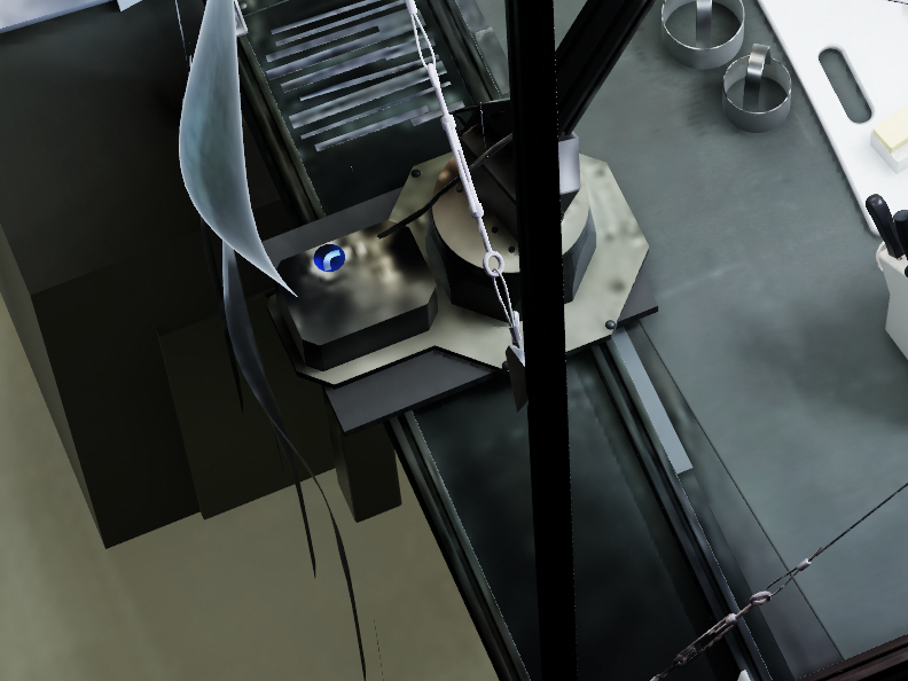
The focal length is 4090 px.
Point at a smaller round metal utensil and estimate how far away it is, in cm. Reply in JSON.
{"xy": [752, 115], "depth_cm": 333.3}
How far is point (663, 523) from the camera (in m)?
3.189
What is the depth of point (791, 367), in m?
3.252
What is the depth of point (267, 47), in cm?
340.8
